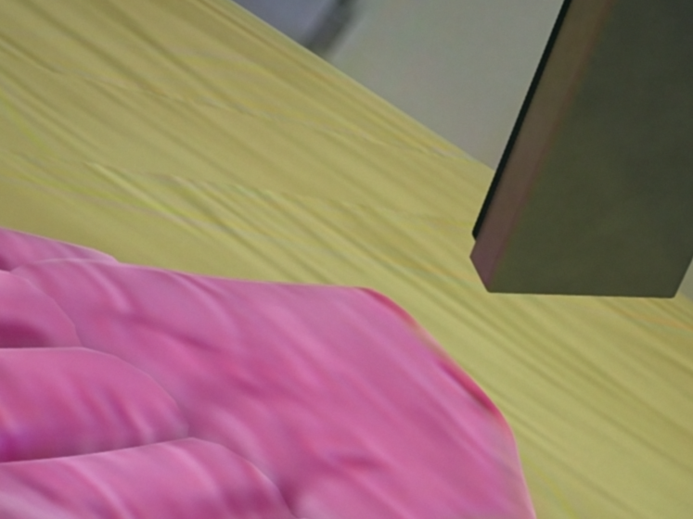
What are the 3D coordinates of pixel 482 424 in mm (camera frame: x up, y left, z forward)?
(-27, -23, 595)

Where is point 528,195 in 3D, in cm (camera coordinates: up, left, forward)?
(0.7, -1.9, 37.6)

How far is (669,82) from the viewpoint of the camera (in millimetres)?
371

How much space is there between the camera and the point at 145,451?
517mm

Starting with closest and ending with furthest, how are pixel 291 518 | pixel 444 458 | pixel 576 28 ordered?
pixel 576 28, pixel 291 518, pixel 444 458

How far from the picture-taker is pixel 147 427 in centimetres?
52.4

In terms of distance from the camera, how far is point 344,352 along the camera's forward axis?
0.58 meters

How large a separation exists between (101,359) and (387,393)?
0.06m

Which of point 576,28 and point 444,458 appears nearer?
point 576,28

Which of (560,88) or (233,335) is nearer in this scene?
(560,88)

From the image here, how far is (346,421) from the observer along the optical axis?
1.831 ft

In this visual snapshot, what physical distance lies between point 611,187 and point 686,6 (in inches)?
0.95

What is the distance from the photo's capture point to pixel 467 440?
1.911 ft

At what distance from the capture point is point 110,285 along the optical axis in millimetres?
552

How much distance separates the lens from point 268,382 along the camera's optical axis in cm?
55.3

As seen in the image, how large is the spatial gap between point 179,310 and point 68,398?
1.94 inches

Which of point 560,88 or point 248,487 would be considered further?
point 248,487

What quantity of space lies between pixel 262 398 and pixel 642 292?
0.16m

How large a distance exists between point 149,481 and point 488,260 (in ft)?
0.44

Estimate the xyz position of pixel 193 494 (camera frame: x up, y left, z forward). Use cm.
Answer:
(-3.4, 2.2, 51.2)

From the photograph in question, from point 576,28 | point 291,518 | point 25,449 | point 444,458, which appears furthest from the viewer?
point 444,458

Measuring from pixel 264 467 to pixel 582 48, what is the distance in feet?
0.59

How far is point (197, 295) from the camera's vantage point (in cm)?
56.9
